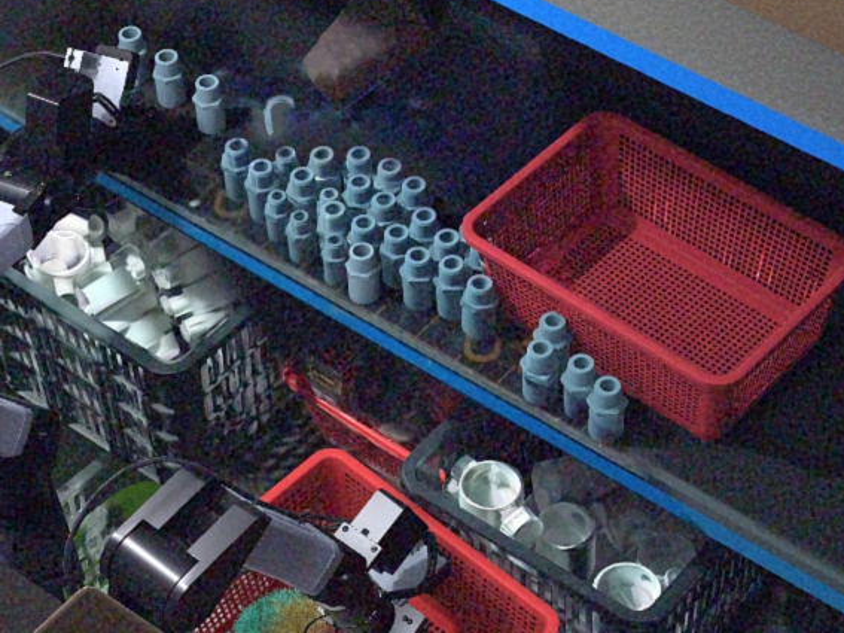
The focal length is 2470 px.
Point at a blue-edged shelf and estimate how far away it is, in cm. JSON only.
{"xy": [590, 459], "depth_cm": 236.8}
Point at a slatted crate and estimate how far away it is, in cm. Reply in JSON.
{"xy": [183, 407], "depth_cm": 271.0}
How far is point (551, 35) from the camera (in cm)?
272.2
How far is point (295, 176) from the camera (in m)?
2.514
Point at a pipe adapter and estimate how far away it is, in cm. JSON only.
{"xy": [547, 367], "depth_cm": 234.5}
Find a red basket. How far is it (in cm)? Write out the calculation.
Location: (792, 325)
Edge pixels: (511, 177), (803, 356)
Span in the image = √((803 - 511)² + (356 - 177)²) = 342 px
True span ≈ 33.5 cm
Distance from the camera = focal length · true span / span in the image = 2470 · 33.5 / 342 = 241.9 cm
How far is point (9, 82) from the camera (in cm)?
271.1
